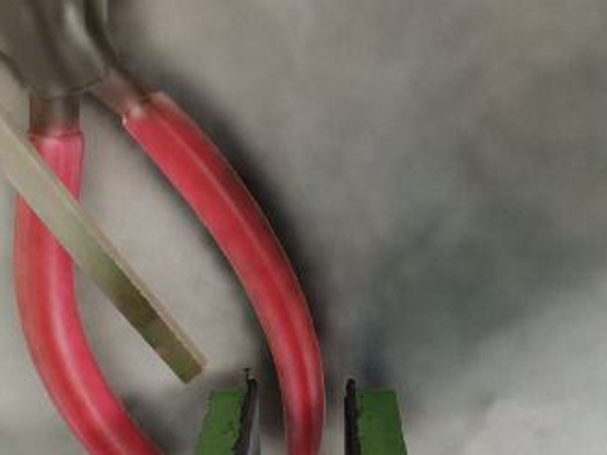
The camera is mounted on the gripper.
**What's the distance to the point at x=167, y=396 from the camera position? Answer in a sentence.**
The picture puts the point at x=167, y=396 at a depth of 8.9cm.

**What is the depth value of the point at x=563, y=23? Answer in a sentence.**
The range from the camera to the point at x=563, y=23 is 5.3cm.

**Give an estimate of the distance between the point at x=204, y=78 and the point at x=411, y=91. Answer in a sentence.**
The distance from the point at x=204, y=78 to the point at x=411, y=91 is 3.4cm.

